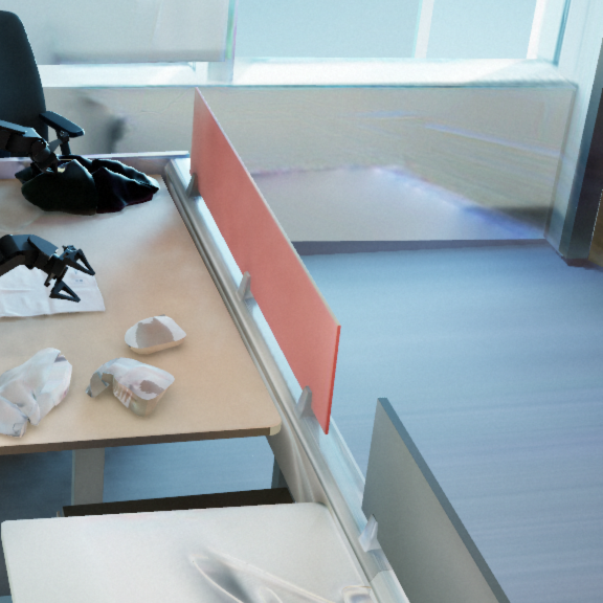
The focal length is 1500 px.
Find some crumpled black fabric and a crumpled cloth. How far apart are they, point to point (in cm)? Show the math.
Crumpled black fabric: pixel (63, 191), depth ≈ 479.2 cm
Crumpled cloth: pixel (49, 374), depth ≈ 382.2 cm
Difference across the image ≈ 54.2 cm
Depth difference = 479.2 - 382.2 = 97.0 cm
Total distance = √(difference across the image² + depth difference²) = √(54.2² + 97.0²) = 111.1 cm
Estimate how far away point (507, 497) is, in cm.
486.5
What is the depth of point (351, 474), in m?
3.562
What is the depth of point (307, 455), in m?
3.668
